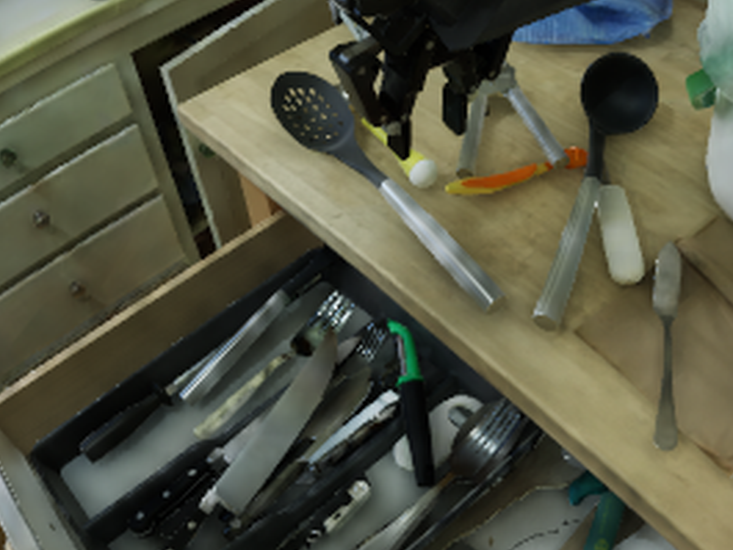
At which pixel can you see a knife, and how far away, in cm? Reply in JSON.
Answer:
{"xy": [147, 518], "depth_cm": 65.4}

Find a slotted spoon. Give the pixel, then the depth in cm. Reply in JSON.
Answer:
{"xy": [452, 250], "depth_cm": 59.7}

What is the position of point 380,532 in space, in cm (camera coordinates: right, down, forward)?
(1.5, 23.0, 63.9)

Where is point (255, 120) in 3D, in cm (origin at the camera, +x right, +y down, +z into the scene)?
(-11.7, -16.7, 78.1)

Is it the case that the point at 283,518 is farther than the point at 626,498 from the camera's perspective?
Yes

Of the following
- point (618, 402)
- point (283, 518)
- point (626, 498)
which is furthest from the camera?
point (283, 518)

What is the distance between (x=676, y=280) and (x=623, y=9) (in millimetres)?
414

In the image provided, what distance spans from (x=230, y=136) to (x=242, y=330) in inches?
8.11

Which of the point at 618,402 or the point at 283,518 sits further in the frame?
the point at 283,518

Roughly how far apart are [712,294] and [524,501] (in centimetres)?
26.0

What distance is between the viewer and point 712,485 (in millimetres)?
468

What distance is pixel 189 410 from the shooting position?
0.759m

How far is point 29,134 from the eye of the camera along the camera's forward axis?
1093mm

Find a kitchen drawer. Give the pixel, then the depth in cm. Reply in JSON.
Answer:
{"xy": [142, 247], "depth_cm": 139.3}

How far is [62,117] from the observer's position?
1.121m

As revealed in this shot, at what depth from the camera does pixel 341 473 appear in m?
0.687

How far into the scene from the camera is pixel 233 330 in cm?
80.8

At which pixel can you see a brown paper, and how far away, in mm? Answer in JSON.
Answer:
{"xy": [728, 393], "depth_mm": 511}

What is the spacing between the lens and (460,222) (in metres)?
0.653

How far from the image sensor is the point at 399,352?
759 millimetres

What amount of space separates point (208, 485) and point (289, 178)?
0.308m
